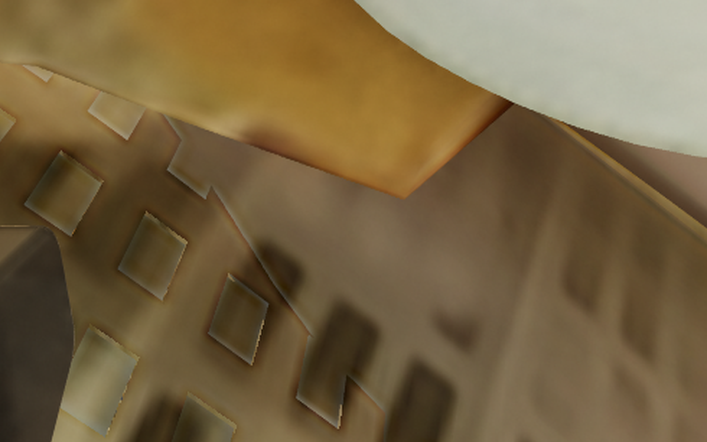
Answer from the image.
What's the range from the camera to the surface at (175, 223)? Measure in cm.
28.9
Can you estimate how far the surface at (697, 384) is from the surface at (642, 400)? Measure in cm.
2.9
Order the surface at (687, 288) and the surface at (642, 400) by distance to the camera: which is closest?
surface at (642, 400)
